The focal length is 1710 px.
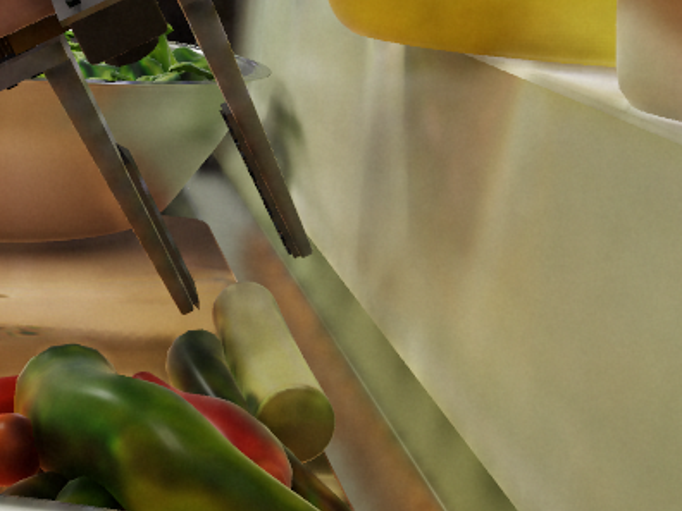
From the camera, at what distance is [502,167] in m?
0.393

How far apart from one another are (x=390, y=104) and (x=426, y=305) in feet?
0.278

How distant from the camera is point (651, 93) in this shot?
30.7cm

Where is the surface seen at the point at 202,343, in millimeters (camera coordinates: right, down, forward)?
(-39, 25, 482)

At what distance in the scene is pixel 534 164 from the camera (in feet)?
1.209

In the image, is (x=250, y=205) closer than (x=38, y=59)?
No

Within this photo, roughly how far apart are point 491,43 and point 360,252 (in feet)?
0.497

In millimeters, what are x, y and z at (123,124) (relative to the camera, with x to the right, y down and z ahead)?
(-80, -48, 632)

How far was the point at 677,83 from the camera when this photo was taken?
30.0 centimetres

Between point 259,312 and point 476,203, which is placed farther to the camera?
point 259,312

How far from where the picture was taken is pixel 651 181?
0.300 metres

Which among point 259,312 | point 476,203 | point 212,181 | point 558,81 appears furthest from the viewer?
point 212,181

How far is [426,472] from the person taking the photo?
1.263ft

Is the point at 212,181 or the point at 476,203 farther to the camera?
the point at 212,181

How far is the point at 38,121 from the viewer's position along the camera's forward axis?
0.614 meters

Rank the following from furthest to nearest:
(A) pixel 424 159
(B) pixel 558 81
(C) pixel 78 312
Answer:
(C) pixel 78 312, (A) pixel 424 159, (B) pixel 558 81

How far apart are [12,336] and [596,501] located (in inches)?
10.27

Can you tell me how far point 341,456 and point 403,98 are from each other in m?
0.106

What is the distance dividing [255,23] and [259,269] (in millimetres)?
214

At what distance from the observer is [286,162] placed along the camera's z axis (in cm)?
70.3

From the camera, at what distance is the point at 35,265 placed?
2.065ft

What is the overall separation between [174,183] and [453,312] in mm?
281

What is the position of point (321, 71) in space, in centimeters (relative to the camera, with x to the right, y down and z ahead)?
(-0.7, -6.9, 63.7)
